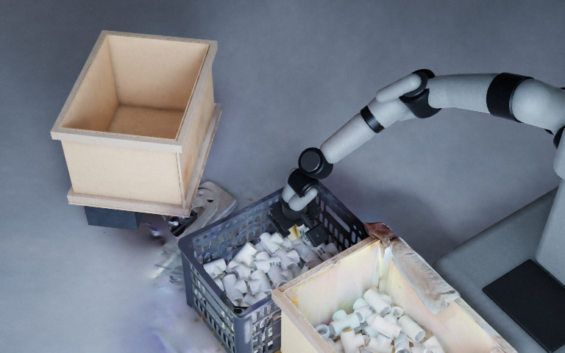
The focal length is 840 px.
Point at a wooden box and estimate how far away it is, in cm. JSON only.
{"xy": [156, 126], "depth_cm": 234.8}
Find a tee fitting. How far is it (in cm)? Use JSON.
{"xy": [237, 291], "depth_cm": 193.7}
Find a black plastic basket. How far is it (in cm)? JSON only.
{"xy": [245, 336], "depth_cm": 182.0}
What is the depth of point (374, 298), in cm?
194.6
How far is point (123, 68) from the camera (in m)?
2.317
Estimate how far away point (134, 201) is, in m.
2.116
